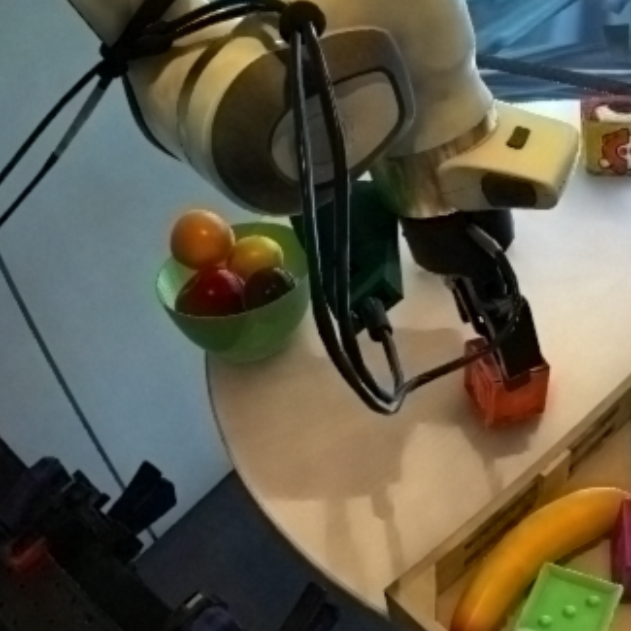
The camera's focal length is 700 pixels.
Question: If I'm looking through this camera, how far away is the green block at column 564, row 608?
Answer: 37.7 cm

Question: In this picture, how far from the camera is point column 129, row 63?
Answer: 39.2 cm

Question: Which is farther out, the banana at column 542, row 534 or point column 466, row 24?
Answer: the banana at column 542, row 534

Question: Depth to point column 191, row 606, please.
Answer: 47.5 cm

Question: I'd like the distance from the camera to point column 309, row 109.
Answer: 31.5 cm

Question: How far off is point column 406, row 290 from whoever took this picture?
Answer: 72.7 cm

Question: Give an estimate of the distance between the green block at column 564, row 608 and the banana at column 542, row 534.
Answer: 6.5 cm

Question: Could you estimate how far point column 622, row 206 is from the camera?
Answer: 78.5 cm

